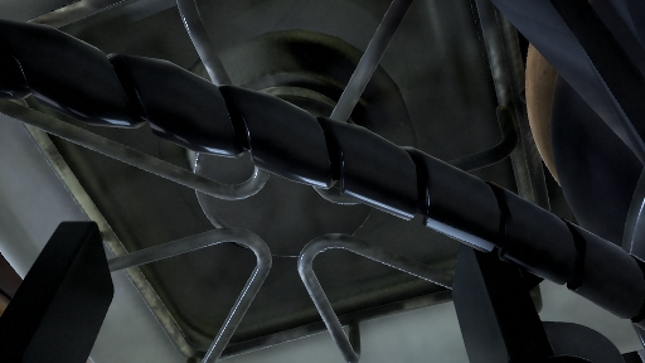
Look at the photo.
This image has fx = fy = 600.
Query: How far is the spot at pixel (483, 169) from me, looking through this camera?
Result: approximately 312 millimetres
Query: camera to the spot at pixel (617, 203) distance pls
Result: approximately 164 millimetres
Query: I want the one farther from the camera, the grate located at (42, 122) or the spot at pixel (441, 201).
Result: the grate located at (42, 122)
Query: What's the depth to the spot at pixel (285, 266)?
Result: approximately 353 millimetres
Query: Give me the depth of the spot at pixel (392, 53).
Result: approximately 285 millimetres
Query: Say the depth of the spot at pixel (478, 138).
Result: approximately 301 millimetres
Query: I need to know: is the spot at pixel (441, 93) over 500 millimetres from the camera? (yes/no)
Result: no
